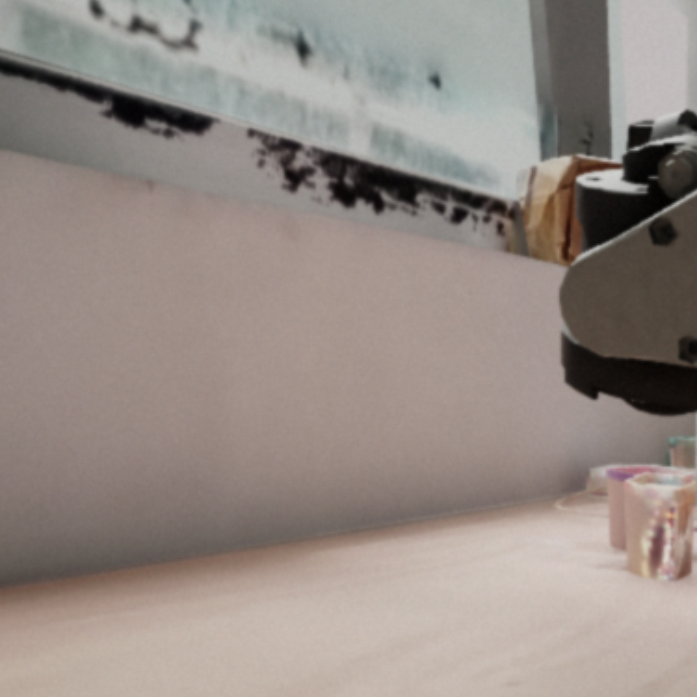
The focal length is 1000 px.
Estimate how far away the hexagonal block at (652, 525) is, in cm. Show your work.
Actual size ≈ 3.5 cm
Edge pixels: (626, 524), (692, 528)
Size in the image = √((692 − 626)² + (528 − 524)²) = 66 px
Depth = focal length × actual size / size in the image = 1000 × 3.5 / 66 = 53.0 cm
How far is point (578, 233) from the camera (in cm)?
107.5
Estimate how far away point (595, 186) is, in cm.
27.4
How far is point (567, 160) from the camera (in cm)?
99.5
